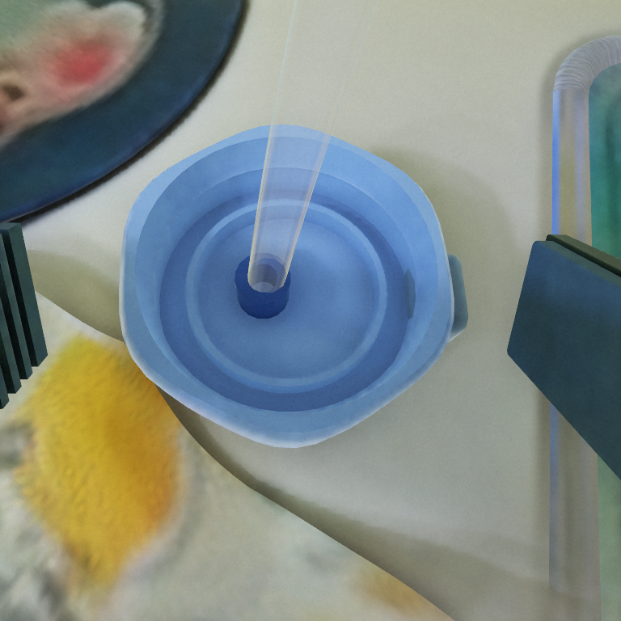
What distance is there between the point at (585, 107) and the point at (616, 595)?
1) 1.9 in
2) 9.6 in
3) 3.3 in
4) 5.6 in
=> 4
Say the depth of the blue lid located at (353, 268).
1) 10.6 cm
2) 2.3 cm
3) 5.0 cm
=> 1
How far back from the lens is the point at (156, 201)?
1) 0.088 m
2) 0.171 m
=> 1
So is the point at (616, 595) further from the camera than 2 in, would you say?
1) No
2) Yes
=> 2
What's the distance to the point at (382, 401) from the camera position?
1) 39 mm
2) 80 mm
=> 2
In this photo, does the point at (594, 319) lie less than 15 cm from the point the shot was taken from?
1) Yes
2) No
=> 1
